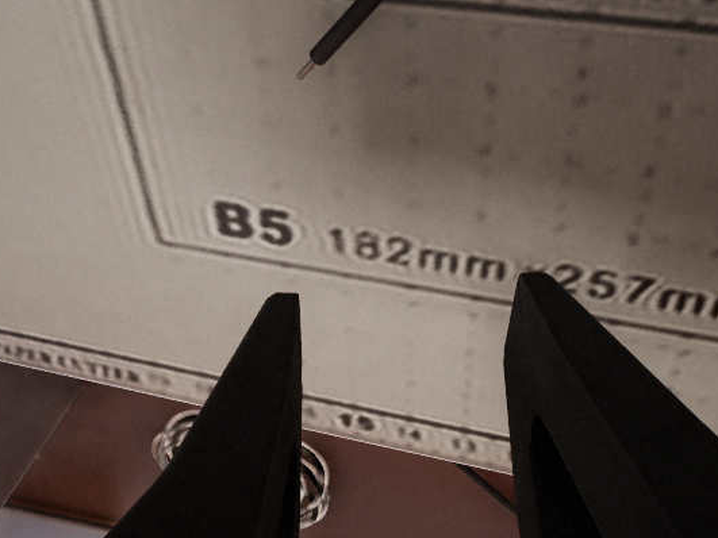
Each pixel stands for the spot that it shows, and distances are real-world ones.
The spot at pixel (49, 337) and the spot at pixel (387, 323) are 7cm apart.
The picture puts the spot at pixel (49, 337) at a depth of 17cm.
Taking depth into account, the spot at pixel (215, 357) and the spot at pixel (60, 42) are 6cm apart.
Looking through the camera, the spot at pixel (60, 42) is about 12cm away.
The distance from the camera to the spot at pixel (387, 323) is 14cm.
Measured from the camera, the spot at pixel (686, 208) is 11cm away.
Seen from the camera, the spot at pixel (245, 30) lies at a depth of 11cm.
